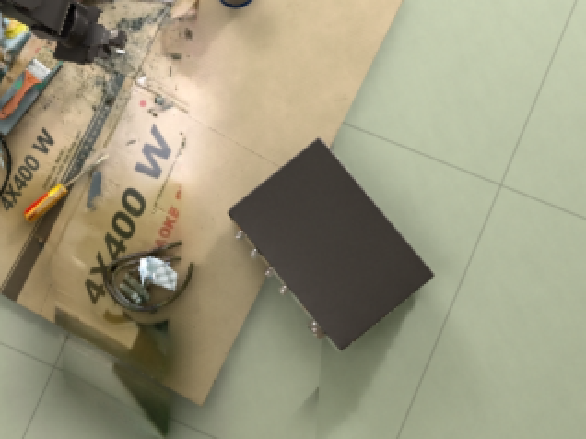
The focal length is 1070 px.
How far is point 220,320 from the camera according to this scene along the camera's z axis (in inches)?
73.67

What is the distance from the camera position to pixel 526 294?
73.66 inches

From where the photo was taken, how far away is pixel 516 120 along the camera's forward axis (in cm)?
191.6

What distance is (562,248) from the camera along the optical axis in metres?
1.88

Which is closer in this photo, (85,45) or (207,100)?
(85,45)

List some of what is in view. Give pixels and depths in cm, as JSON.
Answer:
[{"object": "amplifier", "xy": [354, 277], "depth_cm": 177.0}]

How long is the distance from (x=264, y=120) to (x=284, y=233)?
0.25 metres

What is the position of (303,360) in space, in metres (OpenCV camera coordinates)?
(0.018, 0.245, 1.865)

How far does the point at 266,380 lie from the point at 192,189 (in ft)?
1.19

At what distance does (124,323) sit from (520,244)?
0.70 meters

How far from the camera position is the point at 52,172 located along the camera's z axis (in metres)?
1.92

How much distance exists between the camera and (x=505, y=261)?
188.0 cm

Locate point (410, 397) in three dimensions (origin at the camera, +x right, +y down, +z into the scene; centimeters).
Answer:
(20.1, 30.6, 185.1)

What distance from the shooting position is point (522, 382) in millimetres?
1849

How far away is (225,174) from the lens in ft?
6.26

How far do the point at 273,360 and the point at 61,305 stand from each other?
1.275ft
